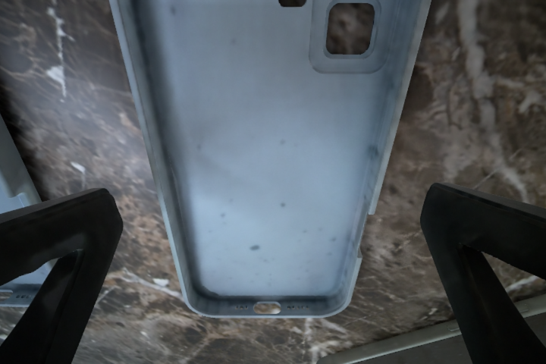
[INFO] point (x=150, y=353) side relative to gripper (left/right): Left.
[INFO] point (x=150, y=353) z-depth: 161 mm.
[INFO] sideways move to the light blue phone case at (x=288, y=181): 7 mm right.
[INFO] measured fingertip distance to point (x=256, y=362): 135 mm.
